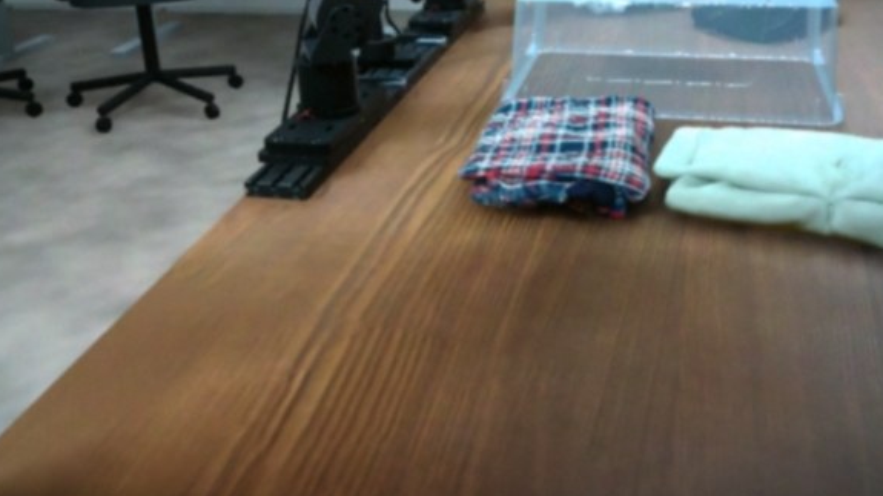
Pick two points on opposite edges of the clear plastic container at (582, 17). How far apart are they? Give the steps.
Actual size ≈ 35.3 cm
Edge pixels: (514, 28), (836, 43)
Size in pixels = √((836 - 514)² + (43 - 28)²) = 322 px
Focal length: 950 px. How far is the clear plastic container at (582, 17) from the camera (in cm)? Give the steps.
Depth = focal length · actual size / size in pixels = 950 · 35.3 / 322 = 104.1 cm
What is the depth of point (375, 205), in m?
0.88
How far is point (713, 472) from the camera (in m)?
0.53
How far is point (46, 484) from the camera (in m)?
0.54
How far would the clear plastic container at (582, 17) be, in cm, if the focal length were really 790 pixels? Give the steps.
Depth = focal length · actual size / size in pixels = 790 · 35.3 / 322 = 86.6 cm
